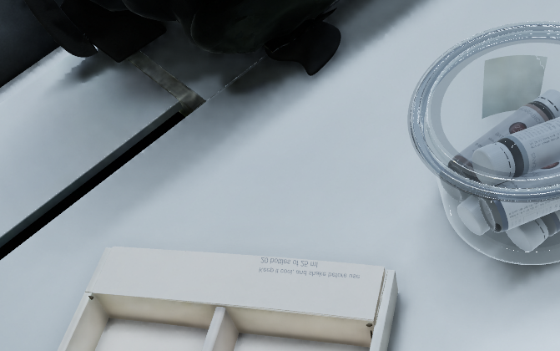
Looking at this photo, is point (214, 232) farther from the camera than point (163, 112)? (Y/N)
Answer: N.
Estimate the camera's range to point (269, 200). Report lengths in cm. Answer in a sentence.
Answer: That's 51.8cm.
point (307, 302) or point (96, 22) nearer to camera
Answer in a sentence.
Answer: It's point (307, 302).
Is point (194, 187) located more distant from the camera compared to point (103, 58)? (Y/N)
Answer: N.
